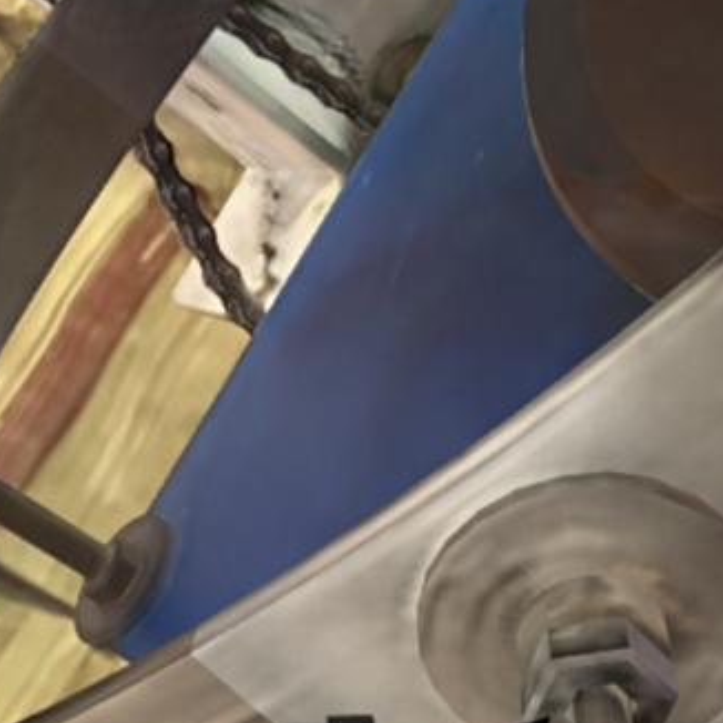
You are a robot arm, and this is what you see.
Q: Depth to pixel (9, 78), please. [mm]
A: 387 mm.
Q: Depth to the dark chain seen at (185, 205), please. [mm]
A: 497 mm.
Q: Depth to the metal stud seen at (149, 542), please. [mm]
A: 458 mm.
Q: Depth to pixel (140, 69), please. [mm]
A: 399 mm.
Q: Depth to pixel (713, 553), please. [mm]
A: 124 mm.
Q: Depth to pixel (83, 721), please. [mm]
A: 139 mm.
